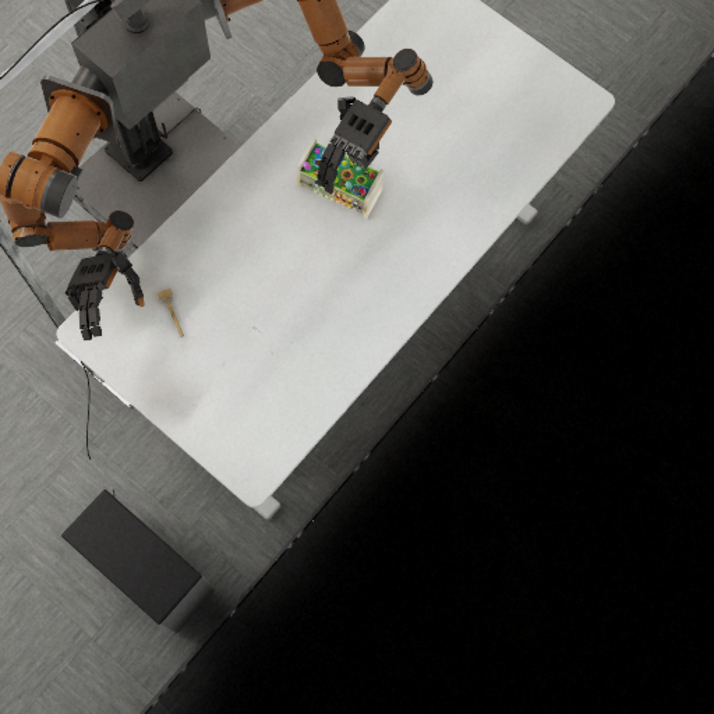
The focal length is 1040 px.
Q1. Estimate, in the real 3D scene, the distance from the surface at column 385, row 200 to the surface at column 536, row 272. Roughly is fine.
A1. 3 feet

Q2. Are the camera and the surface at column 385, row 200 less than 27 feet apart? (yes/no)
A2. yes

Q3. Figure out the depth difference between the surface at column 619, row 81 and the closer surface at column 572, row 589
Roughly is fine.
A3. 2 feet

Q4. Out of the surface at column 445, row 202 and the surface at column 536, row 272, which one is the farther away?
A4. the surface at column 536, row 272

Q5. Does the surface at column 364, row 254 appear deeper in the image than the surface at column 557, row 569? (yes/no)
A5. no

